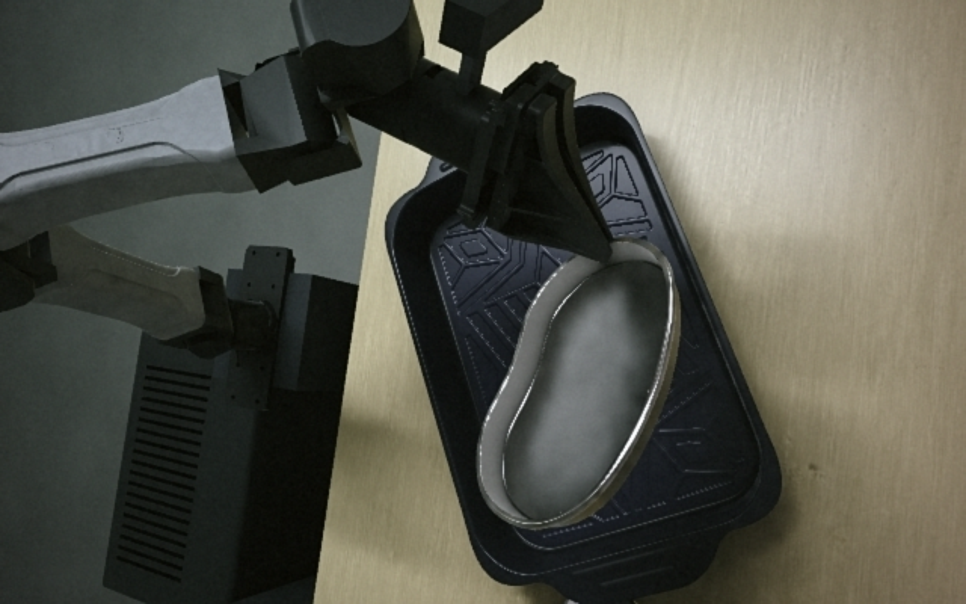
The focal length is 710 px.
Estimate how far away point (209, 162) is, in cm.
45.2
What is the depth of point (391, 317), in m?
0.789
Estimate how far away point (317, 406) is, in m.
1.096
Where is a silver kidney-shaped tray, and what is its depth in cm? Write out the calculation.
Position in the image: (557, 394)
Endpoints: (528, 528), (642, 240)
Apparent size = √((642 − 528)² + (528 − 240)²) = 310 px
Actual size ≈ 19.5 cm
Depth = focal length × actual size / apparent size = 710 × 19.5 / 310 = 44.7 cm
